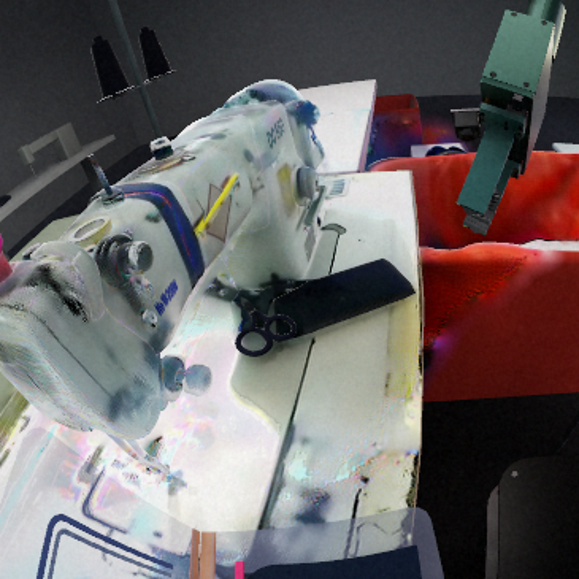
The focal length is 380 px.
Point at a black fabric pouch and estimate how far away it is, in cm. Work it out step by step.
Pixel: (325, 300)
Edges: (285, 315), (401, 273)
Size in pixels = √((401 − 285)² + (315 − 273)²) = 123 px
Real size ≈ 16.0 cm
Distance = focal length × real size ÷ size in pixels = 380 × 16.0 ÷ 123 = 49.4 cm
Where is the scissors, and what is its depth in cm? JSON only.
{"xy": [287, 319], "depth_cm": 44.9}
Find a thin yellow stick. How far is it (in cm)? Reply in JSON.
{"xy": [219, 202], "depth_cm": 31.6}
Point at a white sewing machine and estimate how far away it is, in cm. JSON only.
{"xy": [97, 333], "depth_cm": 20.2}
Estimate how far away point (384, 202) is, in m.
0.65
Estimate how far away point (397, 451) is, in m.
0.30
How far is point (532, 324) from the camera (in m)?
0.58
